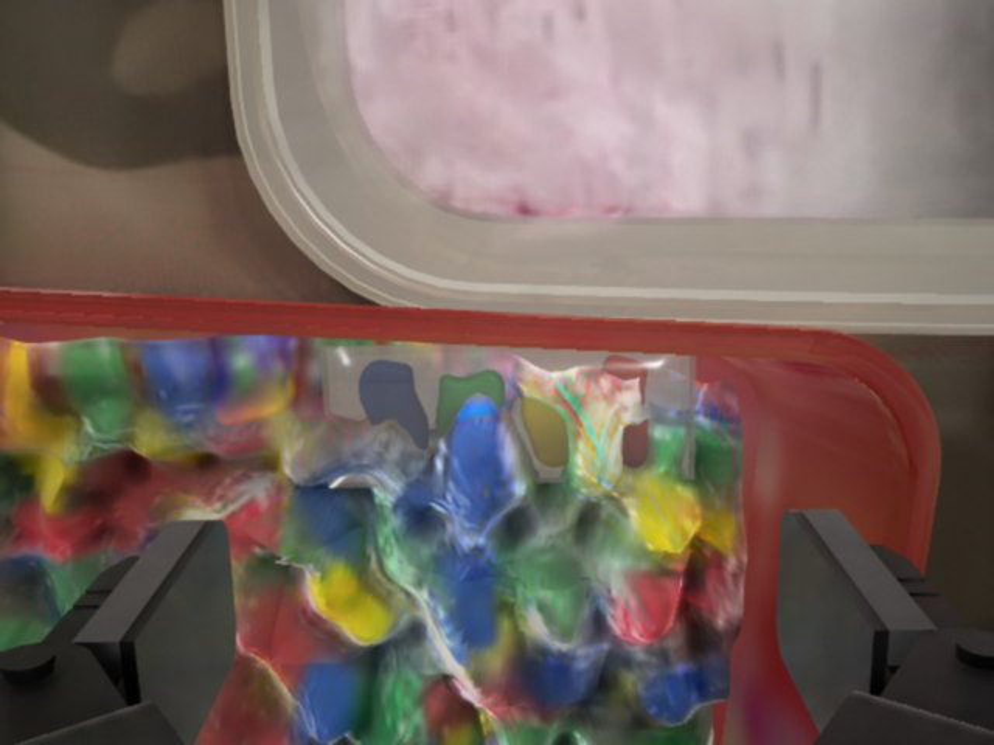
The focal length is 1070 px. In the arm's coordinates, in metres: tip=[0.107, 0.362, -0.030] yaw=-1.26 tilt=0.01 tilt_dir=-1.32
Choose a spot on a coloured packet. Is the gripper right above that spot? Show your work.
Coloured packet: pixel (418, 609)
Spot straight below the gripper: (500, 434)
Gap right in the picture ≈ -0.018 m
Gap up in the picture ≈ -0.040 m
Picture right, in the arm's axes = (cos(yaw), sin(yaw)) = (cos(-1.26), sin(-1.26)) = (0.306, -0.952)
Picture up, in the arm's axes = (-sin(yaw), cos(yaw)) = (0.952, 0.306)
Move = gap right · picture right + gap up · picture up = -0.018 · (0.306, -0.952) + (-0.040) · (0.952, 0.306) = (-0.044, 0.005) m
New position = tip + move = (0.107, 0.362) + (-0.044, 0.005) = (0.063, 0.367) m
Distance to move = √((-0.044)² + 0.005²) = 0.044 m
Lined up (within 0.02 m)? 0.044 ≥ 0.02, so no
